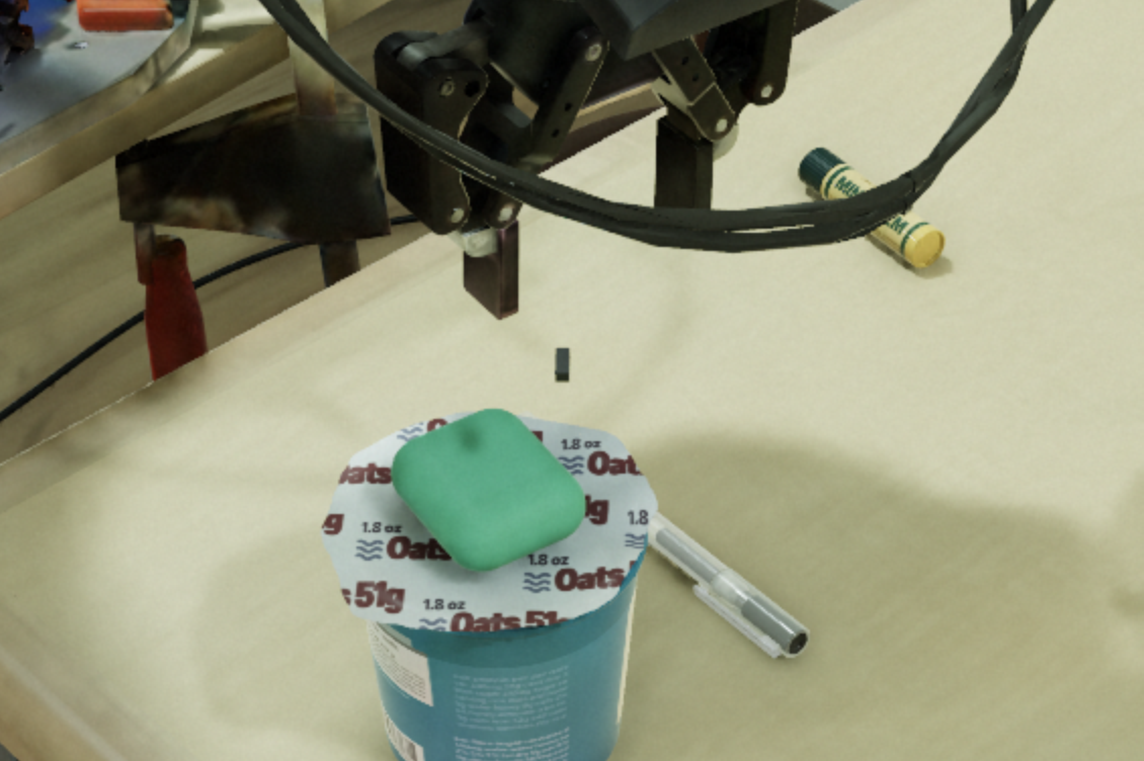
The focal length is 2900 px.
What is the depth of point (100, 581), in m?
0.951
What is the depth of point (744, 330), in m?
1.042
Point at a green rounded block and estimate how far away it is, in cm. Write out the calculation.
Position in the image: (486, 470)
Edge pixels: (433, 535), (541, 443)
Apparent size = √((541 - 433)² + (535 - 443)²) = 142 px
True size ≈ 4.2 cm
Depth = focal length × true size / apparent size = 2900 × 4.2 / 142 = 85.8 cm
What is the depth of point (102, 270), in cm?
240.1
